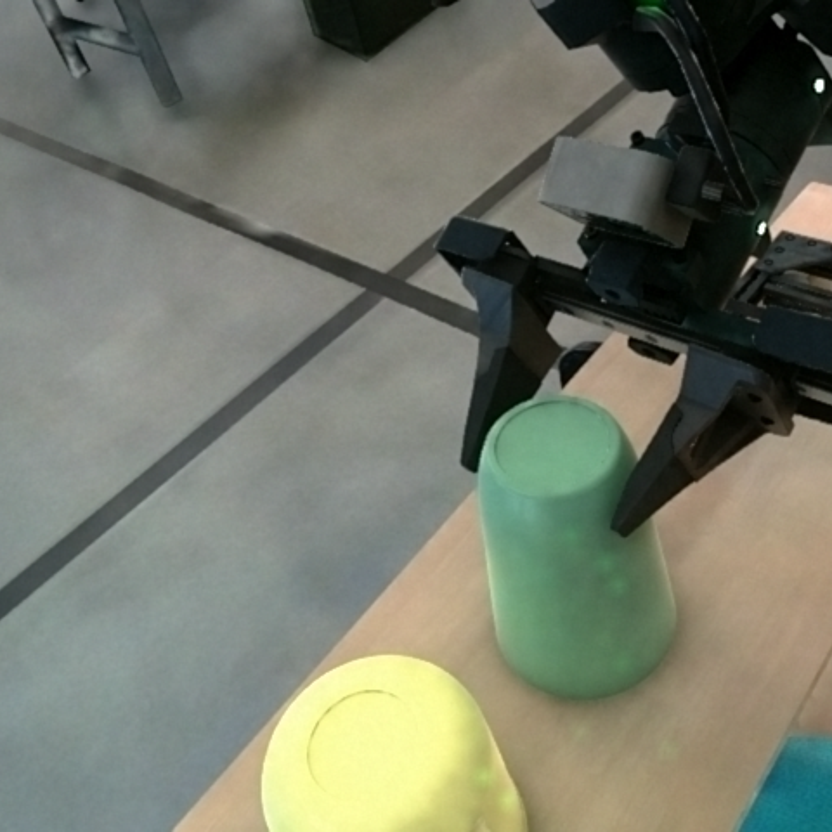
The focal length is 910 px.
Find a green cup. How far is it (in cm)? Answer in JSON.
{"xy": [585, 624], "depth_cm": 36.4}
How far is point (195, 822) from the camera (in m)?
0.392
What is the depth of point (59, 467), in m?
2.028
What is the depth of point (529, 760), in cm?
38.5
